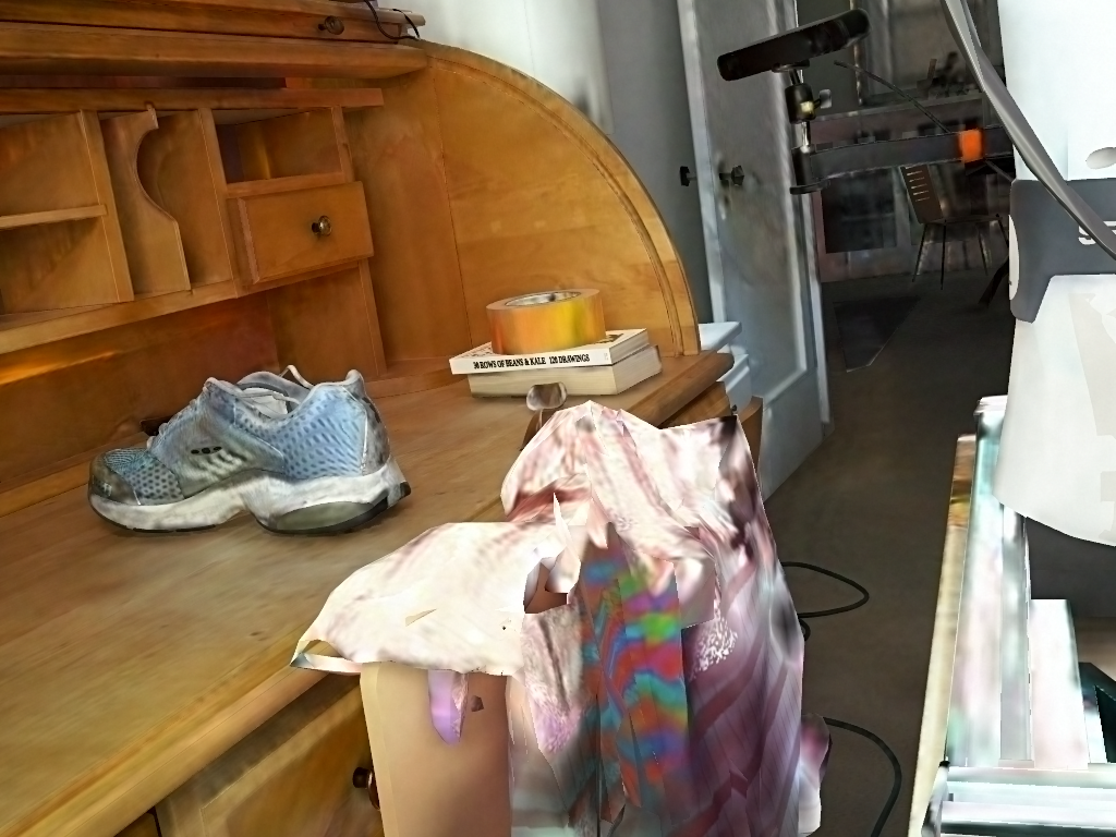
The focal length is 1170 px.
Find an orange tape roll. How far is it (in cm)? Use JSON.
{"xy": [582, 311], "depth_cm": 115.7}
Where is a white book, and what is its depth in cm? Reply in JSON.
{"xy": [625, 343], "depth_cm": 116.0}
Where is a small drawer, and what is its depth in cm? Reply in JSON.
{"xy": [264, 245], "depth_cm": 112.4}
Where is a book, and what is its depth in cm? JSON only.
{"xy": [620, 372], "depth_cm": 113.9}
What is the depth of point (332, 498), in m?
0.79
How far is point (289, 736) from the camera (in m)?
0.61
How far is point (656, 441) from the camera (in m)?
0.60
